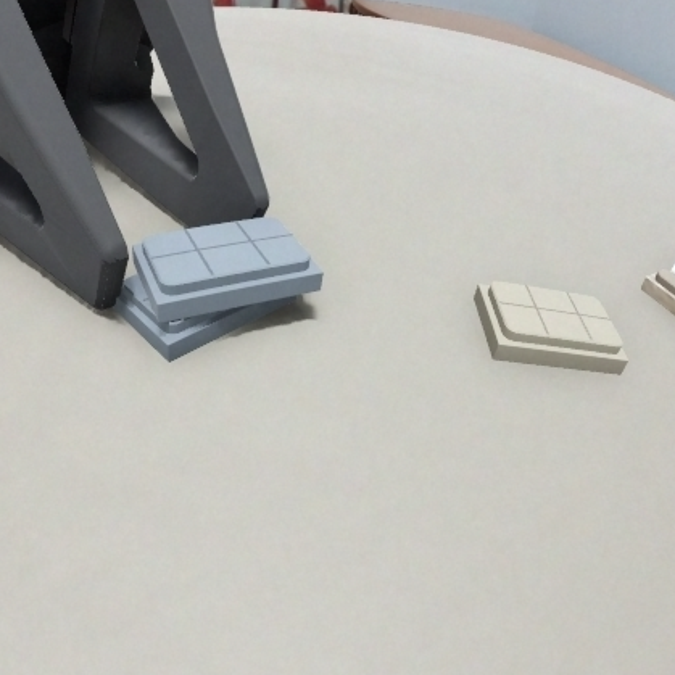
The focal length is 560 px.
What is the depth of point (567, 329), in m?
0.078
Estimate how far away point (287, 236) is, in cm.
8.1
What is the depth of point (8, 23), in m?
0.065
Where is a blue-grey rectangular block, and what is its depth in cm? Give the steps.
Location: (211, 263)
Endpoints: (142, 281), (304, 248)
Apparent size = √((304 − 142)² + (281 − 248)²) = 165 px
Real size ≈ 2.3 cm
Distance = focal length × real size ÷ apparent size = 560 × 2.3 ÷ 165 = 7.8 cm
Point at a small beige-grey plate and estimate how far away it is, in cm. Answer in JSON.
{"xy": [535, 329], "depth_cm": 7.7}
